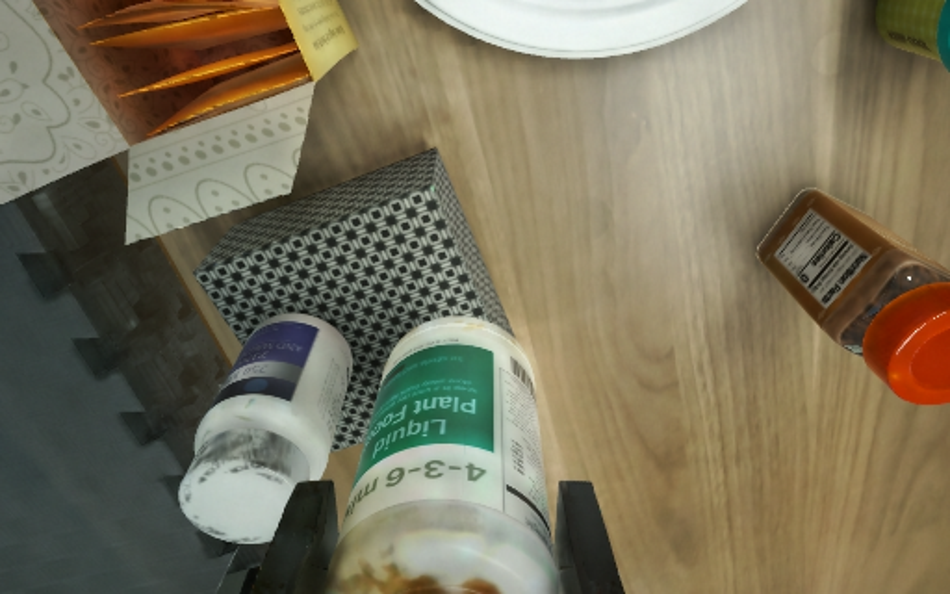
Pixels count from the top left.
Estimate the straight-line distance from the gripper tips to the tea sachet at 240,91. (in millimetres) ~150 mm
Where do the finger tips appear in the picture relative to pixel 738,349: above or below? below
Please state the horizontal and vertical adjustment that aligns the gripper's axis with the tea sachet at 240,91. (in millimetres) 71 mm to the left; 67 mm up
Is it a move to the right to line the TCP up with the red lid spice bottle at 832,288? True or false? true
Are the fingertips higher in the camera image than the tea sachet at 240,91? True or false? false
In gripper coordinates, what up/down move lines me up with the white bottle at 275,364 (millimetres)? 26 mm down
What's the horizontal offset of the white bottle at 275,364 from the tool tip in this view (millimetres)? 68 mm to the left
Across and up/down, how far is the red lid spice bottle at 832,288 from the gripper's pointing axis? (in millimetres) 153 mm to the right; 13 mm down
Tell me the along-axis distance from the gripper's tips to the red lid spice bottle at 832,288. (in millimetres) ~131 mm
